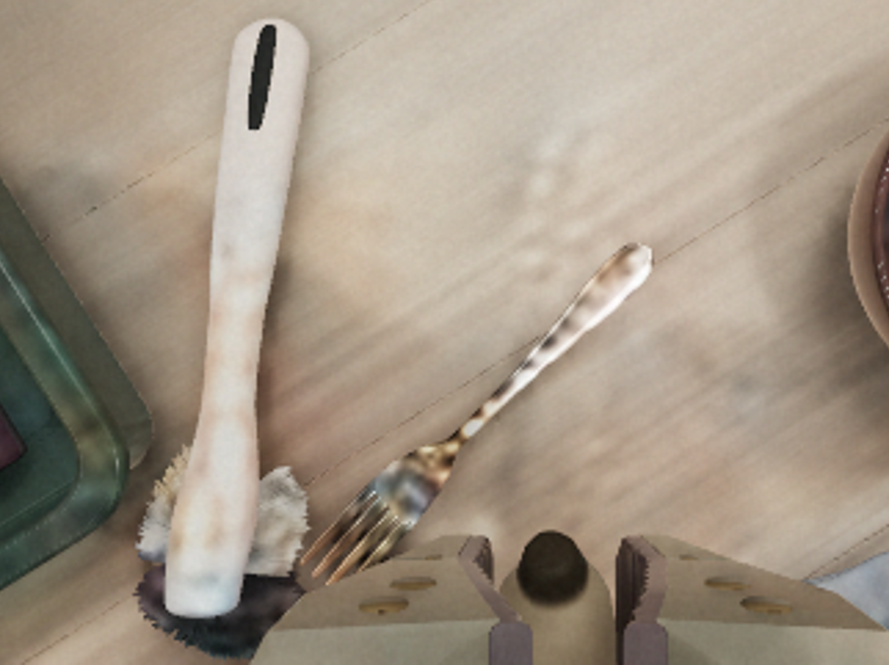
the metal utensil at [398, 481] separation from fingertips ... 17.9 centimetres
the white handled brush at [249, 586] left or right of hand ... Left
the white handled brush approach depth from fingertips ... 14.3 centimetres
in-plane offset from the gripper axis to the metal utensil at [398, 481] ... 6.1 centimetres left, then 1.1 centimetres down
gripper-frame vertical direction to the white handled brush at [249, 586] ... Down
